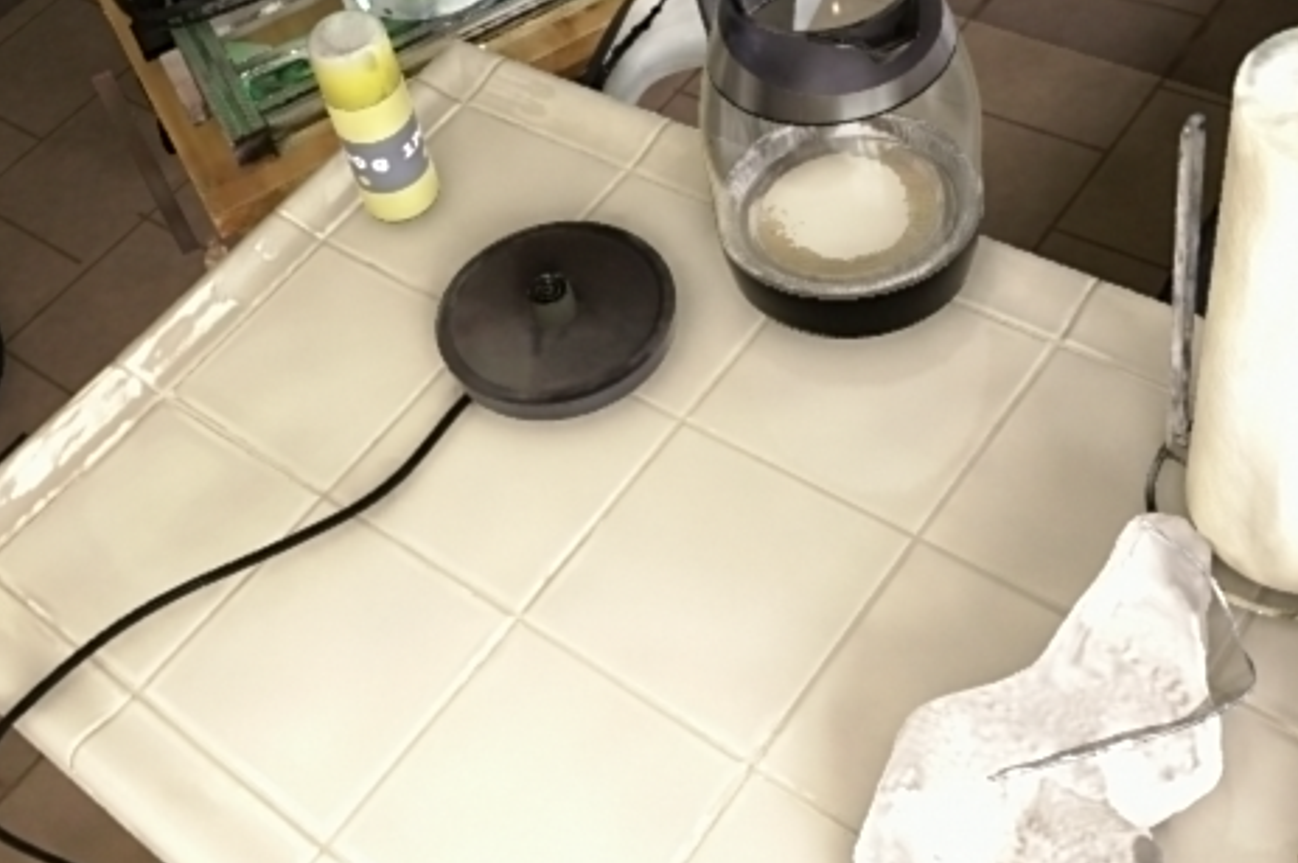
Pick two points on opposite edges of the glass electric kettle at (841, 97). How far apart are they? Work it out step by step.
True span ≈ 15.2 cm
Opposite edges: (698, 124), (975, 73)
Span in the image = √((975 - 698)² + (124 - 73)²) = 282 px
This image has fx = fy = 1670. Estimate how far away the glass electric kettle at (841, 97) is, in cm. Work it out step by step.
Distance = focal length × true span / span in the image = 1670 × 15.2 / 282 = 90.0 cm
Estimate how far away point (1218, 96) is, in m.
2.29
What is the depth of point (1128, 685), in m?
0.75
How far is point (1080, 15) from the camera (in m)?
2.47
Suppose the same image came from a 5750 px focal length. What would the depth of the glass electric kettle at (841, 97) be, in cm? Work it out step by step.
Distance = focal length × true span / span in the image = 5750 × 15.2 / 282 = 309.9 cm
